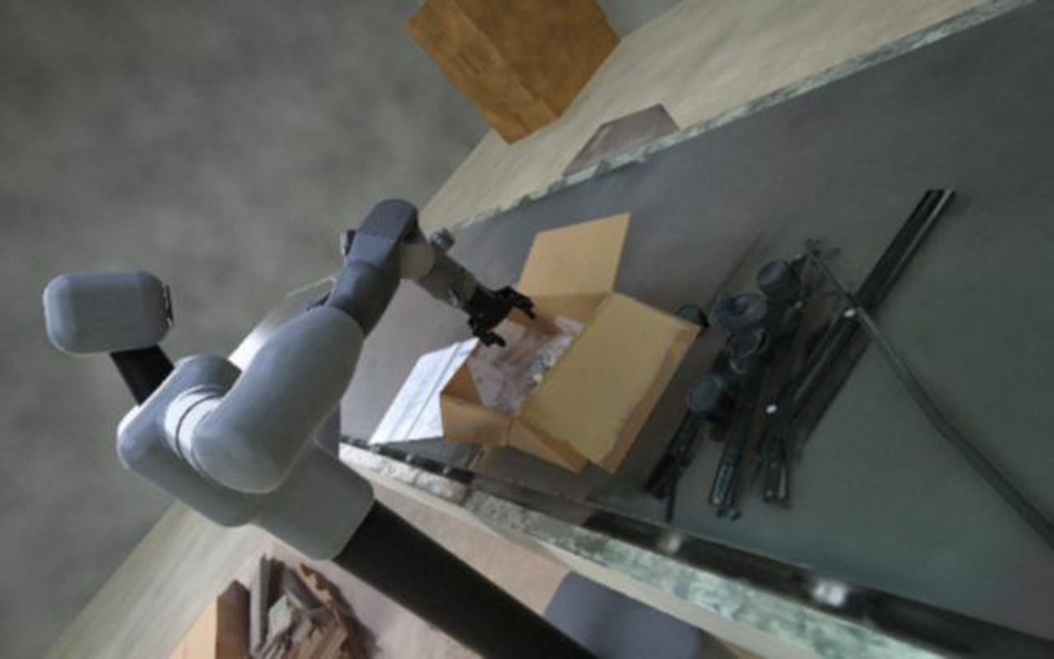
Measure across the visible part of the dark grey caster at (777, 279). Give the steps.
Real size ≈ 5.5 cm
Edges: (765, 265), (791, 296)
Apparent size = √((791 - 765)² + (296 - 265)²) = 40 px
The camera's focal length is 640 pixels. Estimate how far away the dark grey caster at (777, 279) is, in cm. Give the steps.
Distance from the camera = focal length · real size / apparent size = 640 · 5.5 / 40 = 88.0 cm
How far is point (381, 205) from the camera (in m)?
0.791
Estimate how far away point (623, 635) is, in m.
1.424
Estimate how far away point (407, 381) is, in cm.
169.5
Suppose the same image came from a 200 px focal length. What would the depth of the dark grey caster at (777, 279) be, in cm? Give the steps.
Distance from the camera = focal length · real size / apparent size = 200 · 5.5 / 40 = 27.5 cm
